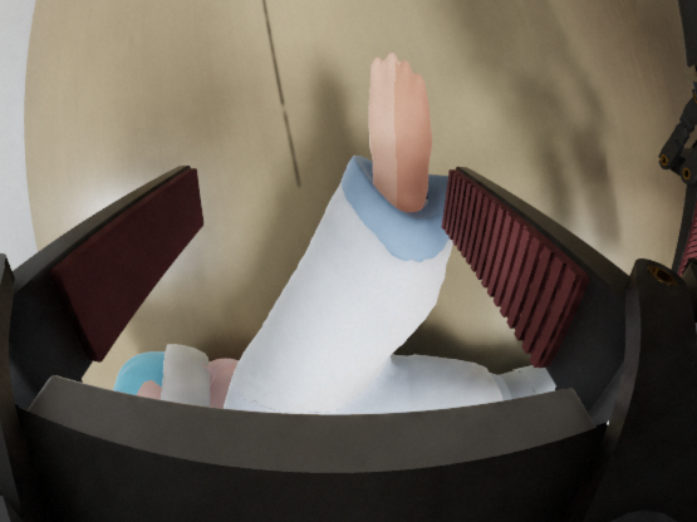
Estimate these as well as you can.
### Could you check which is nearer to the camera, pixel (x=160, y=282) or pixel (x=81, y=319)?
Pixel (x=81, y=319)

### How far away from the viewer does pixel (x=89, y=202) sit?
27 cm

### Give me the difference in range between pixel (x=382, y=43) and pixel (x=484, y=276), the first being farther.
11 cm

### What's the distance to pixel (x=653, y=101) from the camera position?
16 cm

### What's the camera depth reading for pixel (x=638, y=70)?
15 cm

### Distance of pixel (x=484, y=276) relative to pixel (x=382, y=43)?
19 cm

